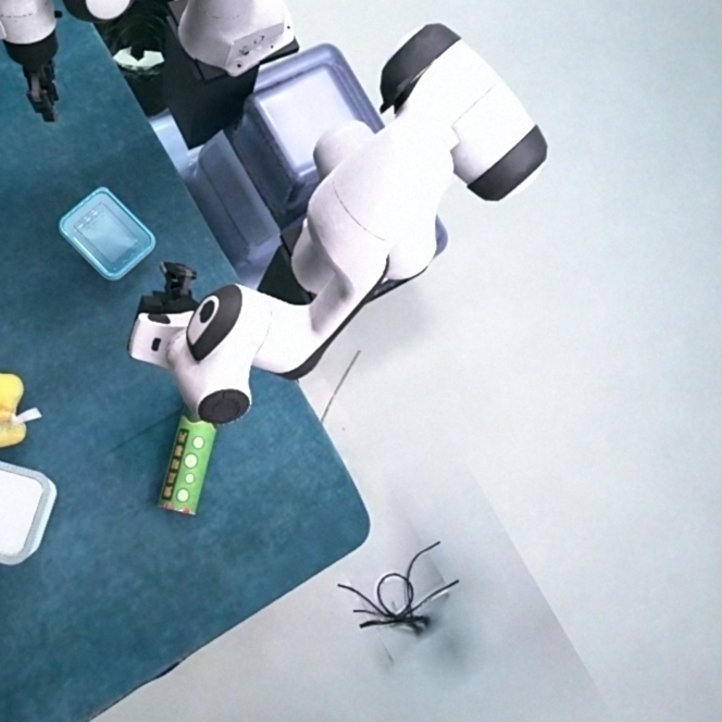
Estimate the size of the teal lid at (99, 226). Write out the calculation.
Real size ≈ 14.1 cm
Endpoints: (77, 204), (135, 262)
Size in the image = sqrt((135 - 77)^2 + (262 - 204)^2) = 82 px
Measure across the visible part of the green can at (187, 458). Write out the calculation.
Real size ≈ 6.4 cm
Endpoints: (171, 454), (207, 464)
Size in the image = sqrt((207 - 171)^2 + (464 - 454)^2) = 37 px
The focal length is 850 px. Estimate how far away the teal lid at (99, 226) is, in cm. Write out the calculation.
Depth = focal length * real size / size in the image = 850 * 14.1 / 82 = 146.2 cm
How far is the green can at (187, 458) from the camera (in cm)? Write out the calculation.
Depth = focal length * real size / size in the image = 850 * 6.4 / 37 = 147.0 cm
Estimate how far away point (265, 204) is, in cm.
178.2
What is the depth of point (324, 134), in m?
1.267
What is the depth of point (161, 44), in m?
2.273
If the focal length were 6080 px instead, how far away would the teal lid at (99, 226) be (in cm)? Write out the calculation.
Depth = focal length * real size / size in the image = 6080 * 14.1 / 82 = 1045.5 cm
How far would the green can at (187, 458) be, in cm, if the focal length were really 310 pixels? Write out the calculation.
Depth = focal length * real size / size in the image = 310 * 6.4 / 37 = 53.6 cm
